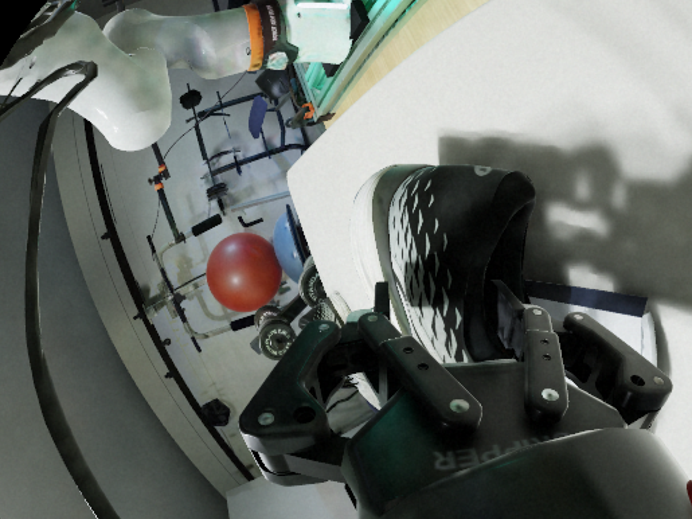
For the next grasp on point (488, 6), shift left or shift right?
right

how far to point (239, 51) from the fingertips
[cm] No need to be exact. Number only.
43

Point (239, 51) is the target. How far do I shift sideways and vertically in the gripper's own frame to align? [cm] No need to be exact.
left 23, up 25

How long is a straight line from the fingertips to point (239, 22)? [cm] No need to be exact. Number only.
45

